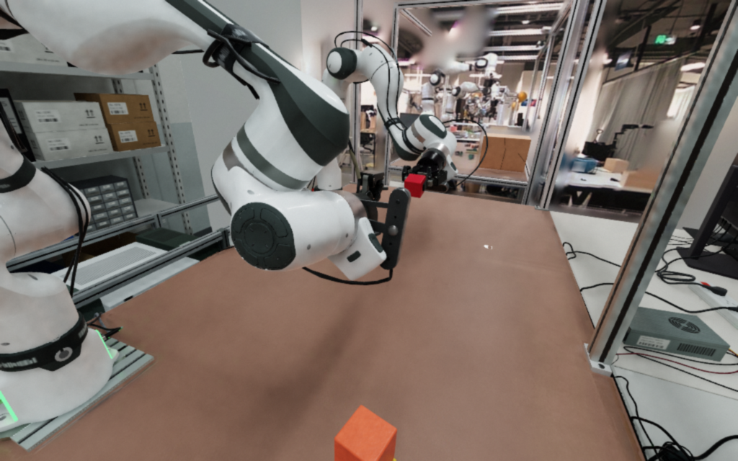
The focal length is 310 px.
A string stretched from the spot at (548,438) to the spot at (671,337) would measure 46 centimeters.
A string stretched from the spot at (179,241) to the spot at (410,388) would measure 141 centimeters.
A string stretched from the spot at (326,330) to the spot at (360,11) would measure 171 centimeters.
The distance between the lens and the spot at (326,330) is 77 centimeters.
The depth at the spot at (548,438) is 54 centimeters.
Ranking the spot at (410,388) and the spot at (360,11) by depth, the farther comes out as the spot at (360,11).
The additional distance from the camera to the spot at (179,241), beyond the spot at (671,337), is 80 centimeters.
The spot at (599,442) appears at a camera distance of 54 centimeters.
